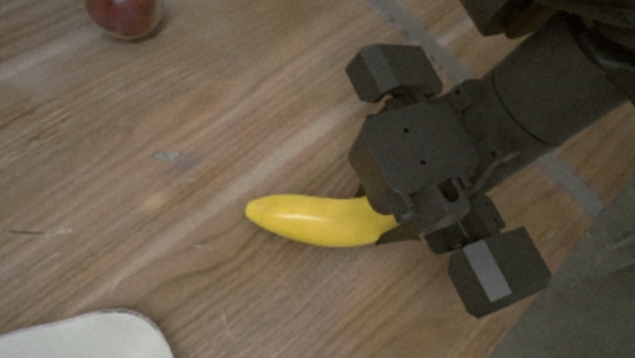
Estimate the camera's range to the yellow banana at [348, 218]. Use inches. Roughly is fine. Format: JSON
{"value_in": 15}
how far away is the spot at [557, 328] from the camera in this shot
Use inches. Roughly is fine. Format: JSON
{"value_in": 38}
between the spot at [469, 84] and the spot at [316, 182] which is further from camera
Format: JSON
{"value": "spot at [316, 182]"}
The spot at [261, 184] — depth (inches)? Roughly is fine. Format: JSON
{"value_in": 16}
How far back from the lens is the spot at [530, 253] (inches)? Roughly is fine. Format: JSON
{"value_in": 13}
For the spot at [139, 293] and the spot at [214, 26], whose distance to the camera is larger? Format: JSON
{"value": "spot at [214, 26]"}
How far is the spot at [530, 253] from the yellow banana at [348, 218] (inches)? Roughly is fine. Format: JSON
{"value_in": 5}
